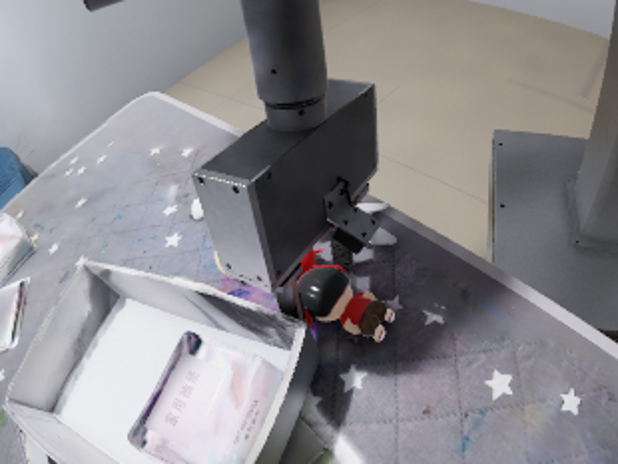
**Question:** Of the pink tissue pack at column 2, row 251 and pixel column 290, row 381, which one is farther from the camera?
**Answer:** I think the pink tissue pack at column 2, row 251.

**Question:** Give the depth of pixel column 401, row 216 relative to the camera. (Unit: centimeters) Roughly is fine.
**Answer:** About 45 cm.

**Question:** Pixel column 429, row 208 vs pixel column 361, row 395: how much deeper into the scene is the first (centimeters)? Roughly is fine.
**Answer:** Estimated 105 cm.

